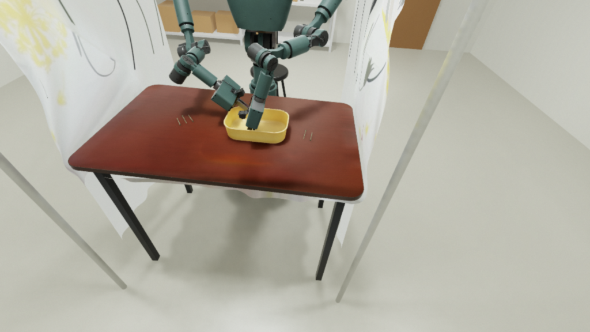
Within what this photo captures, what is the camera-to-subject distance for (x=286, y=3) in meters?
1.12

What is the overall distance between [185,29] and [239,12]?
0.26 metres

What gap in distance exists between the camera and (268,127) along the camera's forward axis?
107.5 centimetres

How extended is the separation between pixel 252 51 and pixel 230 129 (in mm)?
286

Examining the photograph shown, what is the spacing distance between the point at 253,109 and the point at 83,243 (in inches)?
33.23

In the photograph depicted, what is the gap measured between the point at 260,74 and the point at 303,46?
0.20 meters

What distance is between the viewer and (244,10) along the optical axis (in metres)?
1.13

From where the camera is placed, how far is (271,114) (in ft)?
3.54

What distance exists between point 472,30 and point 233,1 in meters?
1.01

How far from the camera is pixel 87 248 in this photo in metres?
1.02

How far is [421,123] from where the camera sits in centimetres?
55.8

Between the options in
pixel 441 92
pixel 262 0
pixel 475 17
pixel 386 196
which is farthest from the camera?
pixel 262 0

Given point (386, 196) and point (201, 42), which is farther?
point (201, 42)

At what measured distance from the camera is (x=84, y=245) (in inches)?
39.39

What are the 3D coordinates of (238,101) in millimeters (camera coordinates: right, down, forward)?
(-225, -260, 1035)

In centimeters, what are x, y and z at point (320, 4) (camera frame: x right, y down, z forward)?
(10.0, -63.2, 101.0)

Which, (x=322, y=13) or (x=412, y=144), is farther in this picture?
(x=322, y=13)

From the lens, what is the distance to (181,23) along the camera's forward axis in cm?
115.6

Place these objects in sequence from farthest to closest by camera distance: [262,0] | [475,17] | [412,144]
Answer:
[262,0] → [412,144] → [475,17]

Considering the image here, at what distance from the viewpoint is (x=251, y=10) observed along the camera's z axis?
1131 millimetres

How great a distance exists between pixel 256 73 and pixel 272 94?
147 mm

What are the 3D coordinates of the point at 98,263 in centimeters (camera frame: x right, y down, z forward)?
(-83.0, 41.3, 109.2)

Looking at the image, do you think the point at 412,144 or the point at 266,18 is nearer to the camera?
the point at 412,144
